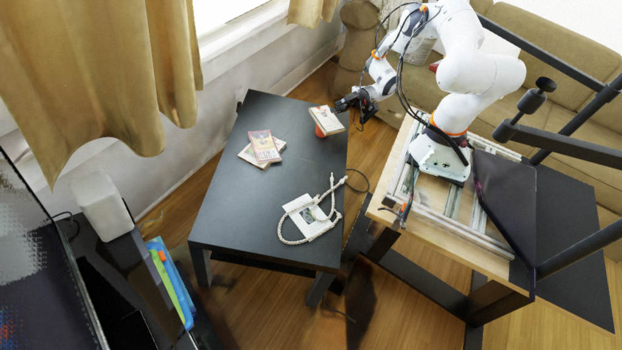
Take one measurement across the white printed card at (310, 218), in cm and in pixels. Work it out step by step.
Real span ≈ 12.2 cm
Edge pixels: (301, 207), (320, 231)
Span in the image = √((320 − 301)² + (231 − 207)²) = 31 px
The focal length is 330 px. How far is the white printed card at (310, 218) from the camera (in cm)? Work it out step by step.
Depth = focal length × real span / span in the image = 330 × 12.2 / 31 = 129.9 cm
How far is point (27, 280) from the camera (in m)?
0.444
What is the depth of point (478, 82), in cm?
85.7
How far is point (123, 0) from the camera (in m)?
0.652
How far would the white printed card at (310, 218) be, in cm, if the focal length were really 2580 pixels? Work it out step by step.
Depth = focal length × real span / span in the image = 2580 × 12.2 / 31 = 1015.4 cm
